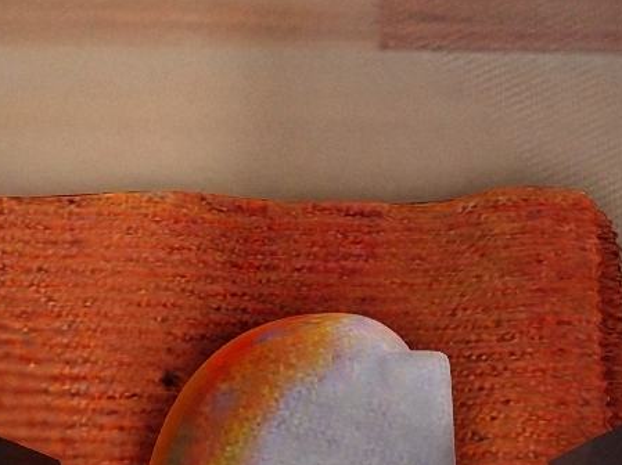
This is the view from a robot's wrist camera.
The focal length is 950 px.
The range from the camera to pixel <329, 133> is 14 cm.
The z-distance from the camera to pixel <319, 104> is 15 cm.
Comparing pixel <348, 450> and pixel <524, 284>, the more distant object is pixel <524, 284>.
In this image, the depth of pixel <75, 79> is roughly 15 cm.
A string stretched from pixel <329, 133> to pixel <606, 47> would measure 5 cm.
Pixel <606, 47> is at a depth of 15 cm.
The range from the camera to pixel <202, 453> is 11 cm.
